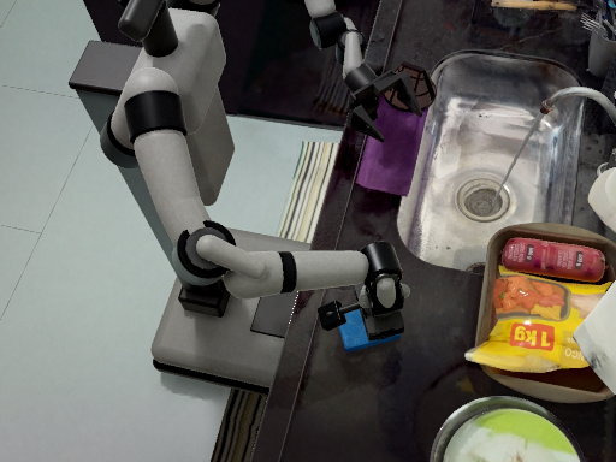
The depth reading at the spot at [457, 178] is 1.77 m.
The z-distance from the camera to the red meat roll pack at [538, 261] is 1.39 m.
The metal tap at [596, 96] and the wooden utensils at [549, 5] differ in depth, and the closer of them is the metal tap.
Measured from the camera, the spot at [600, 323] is 1.11 m away.
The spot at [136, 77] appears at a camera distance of 1.12 m.
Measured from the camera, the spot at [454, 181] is 1.77 m away.
